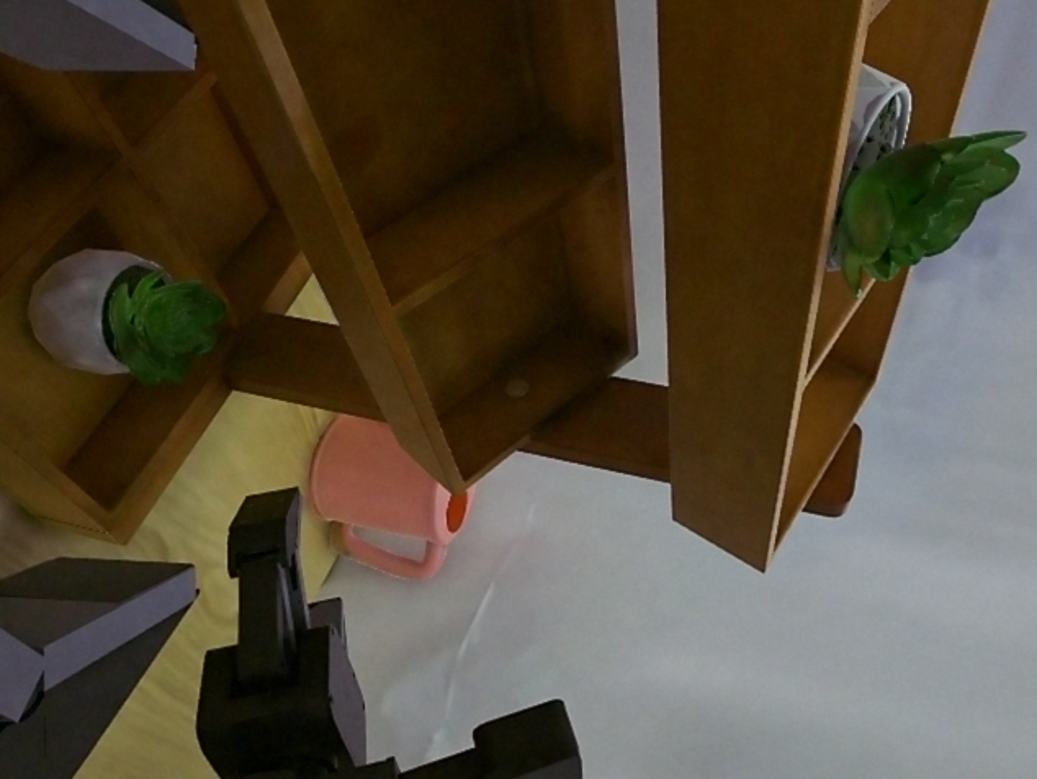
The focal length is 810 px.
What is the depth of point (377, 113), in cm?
31.1
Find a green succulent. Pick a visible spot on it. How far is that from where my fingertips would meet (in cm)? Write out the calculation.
Where the fingertips would meet: pixel (168, 321), depth ≈ 15.6 cm
Green succulent: pixel (164, 324), depth ≈ 41.1 cm
Ahead = object depth − fingertip depth = 41.1 − 15.6 = 25.5 cm
Right of the fingertips ≈ -13.5 cm
Down from the fingertips ≈ -1.4 cm
Distance = √(ahead² + right² + down²) = √(25.5² + (-13.5)² + (-1.4)²) = 28.9 cm
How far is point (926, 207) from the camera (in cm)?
21.7
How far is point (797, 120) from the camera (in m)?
0.20
